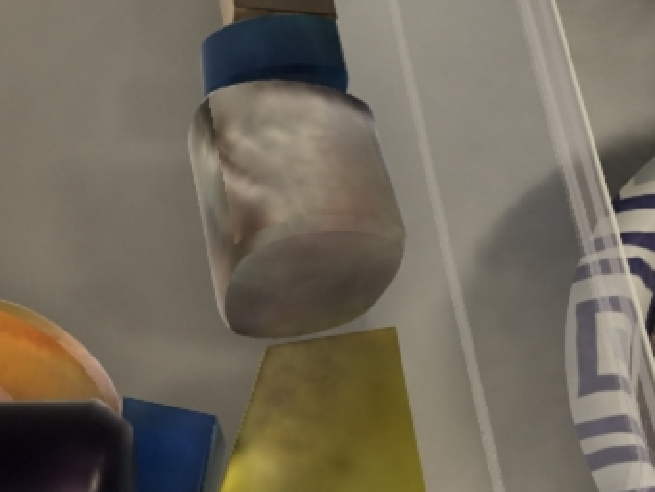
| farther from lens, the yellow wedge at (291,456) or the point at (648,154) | The point at (648,154) |
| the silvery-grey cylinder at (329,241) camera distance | 361 mm |
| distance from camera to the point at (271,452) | 354 mm |
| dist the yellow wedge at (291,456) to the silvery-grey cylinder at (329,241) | 48 mm |
